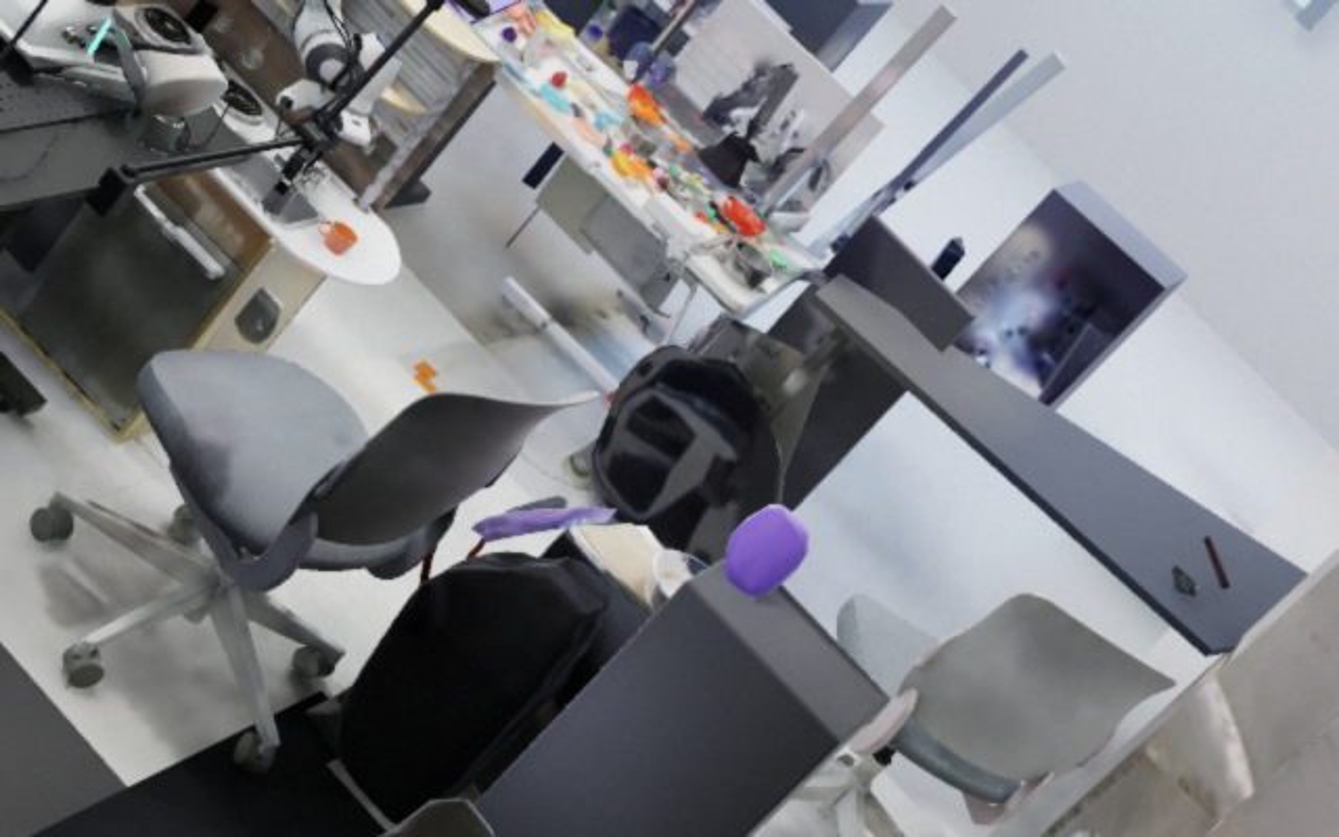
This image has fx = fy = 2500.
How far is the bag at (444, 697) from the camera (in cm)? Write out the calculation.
Real span ≈ 64.9 cm
Edges: (375, 805), (567, 508)
Span in the image = sqrt((567 - 375)^2 + (805 - 508)^2) = 354 px
Distance from the camera = focal length * real span / span in the image = 2500 * 64.9 / 354 = 458.3 cm
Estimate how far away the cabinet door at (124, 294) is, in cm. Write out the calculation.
Real span ≈ 29.7 cm
Edges: (69, 251), (186, 343)
Span in the image = sqrt((186 - 69)^2 + (343 - 251)^2) = 149 px
Distance from the camera = focal length * real span / span in the image = 2500 * 29.7 / 149 = 498.3 cm
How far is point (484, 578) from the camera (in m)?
4.38
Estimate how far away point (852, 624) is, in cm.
534.9
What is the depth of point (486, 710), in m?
4.38
